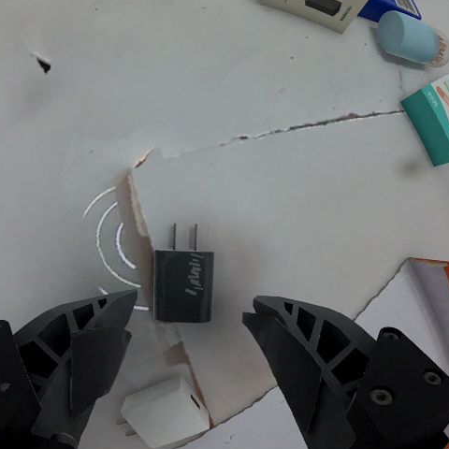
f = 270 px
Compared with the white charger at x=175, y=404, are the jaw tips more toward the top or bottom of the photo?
Top.
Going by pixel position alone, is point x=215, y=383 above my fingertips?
No.
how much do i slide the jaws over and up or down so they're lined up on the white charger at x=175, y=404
Left: 13 mm, down: 83 mm.
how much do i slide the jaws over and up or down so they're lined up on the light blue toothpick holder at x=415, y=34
Right: 190 mm, up: 191 mm.
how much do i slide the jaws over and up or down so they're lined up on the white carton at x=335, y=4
Right: 113 mm, up: 201 mm.
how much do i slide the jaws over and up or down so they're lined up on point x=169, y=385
Left: 17 mm, down: 78 mm.
